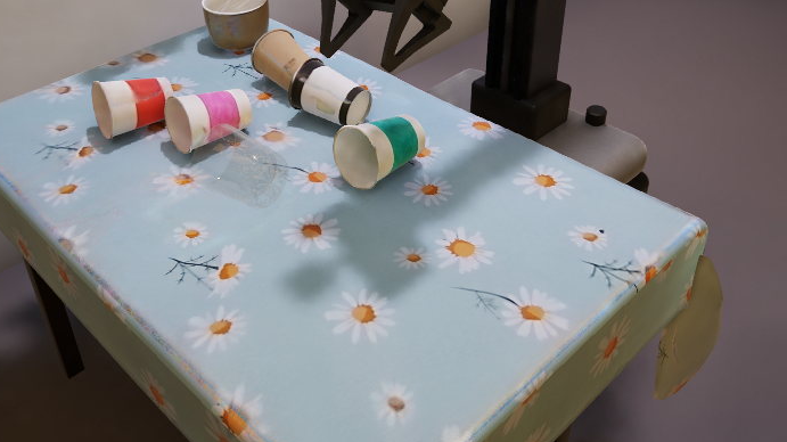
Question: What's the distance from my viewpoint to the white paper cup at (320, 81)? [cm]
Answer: 103.4 centimeters

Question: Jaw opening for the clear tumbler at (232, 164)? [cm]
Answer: 7.2 centimeters

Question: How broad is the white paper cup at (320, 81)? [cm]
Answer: 6.3 centimeters

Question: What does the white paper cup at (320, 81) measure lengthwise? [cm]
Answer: 11.2 centimeters

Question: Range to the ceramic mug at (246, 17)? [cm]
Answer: 120.9 centimeters

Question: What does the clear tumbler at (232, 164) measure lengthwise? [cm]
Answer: 11.1 centimeters

